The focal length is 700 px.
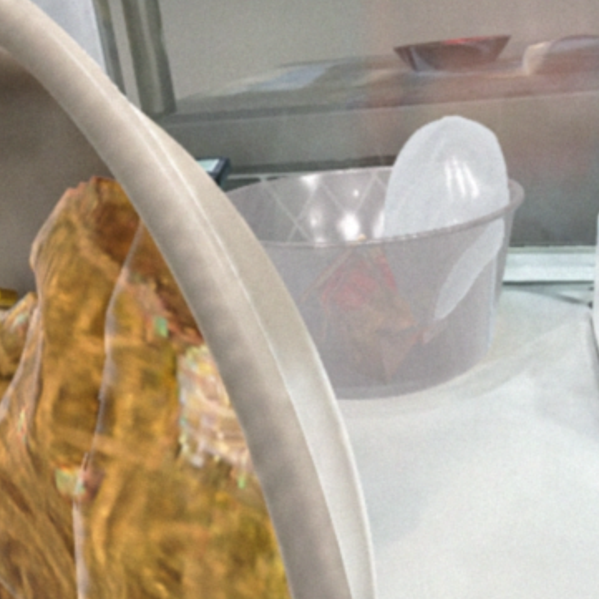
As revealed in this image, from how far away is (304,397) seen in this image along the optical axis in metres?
0.085

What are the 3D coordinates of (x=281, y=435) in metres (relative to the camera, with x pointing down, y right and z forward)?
(0.013, -0.002, 0.066)

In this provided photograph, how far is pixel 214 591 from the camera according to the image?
4.24 inches

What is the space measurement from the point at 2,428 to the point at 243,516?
57 mm

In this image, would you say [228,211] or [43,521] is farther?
[43,521]

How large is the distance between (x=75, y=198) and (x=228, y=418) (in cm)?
4.6

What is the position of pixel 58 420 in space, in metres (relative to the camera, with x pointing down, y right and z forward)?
(0.019, -0.039, 0.116)

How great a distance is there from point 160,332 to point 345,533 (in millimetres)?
42

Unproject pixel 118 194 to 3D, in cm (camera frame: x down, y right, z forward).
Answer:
(-1.7, -2.9, 11.2)

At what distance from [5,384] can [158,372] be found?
0.148 feet

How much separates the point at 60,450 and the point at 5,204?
0.057m

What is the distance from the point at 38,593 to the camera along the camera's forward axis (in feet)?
0.430

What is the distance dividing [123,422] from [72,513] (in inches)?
0.72

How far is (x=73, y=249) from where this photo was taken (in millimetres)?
115

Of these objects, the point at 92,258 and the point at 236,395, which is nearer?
the point at 236,395

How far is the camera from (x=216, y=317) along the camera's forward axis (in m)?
0.069

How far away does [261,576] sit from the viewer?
0.345ft

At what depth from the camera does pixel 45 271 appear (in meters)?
0.121

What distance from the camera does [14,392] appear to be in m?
0.137

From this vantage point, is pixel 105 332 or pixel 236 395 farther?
pixel 105 332

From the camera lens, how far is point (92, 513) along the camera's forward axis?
11.4 centimetres

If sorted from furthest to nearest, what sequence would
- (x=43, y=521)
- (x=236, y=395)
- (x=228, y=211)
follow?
1. (x=43, y=521)
2. (x=228, y=211)
3. (x=236, y=395)

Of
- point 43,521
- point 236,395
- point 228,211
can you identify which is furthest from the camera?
point 43,521
